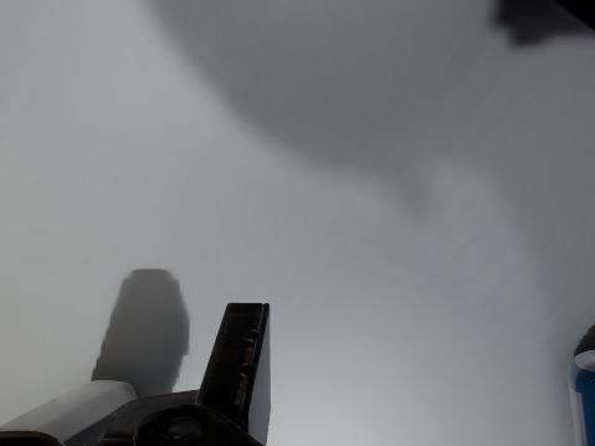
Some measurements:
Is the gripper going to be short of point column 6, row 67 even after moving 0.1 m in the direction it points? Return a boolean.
true
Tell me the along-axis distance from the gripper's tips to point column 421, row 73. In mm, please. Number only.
198
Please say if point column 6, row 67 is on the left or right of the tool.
left
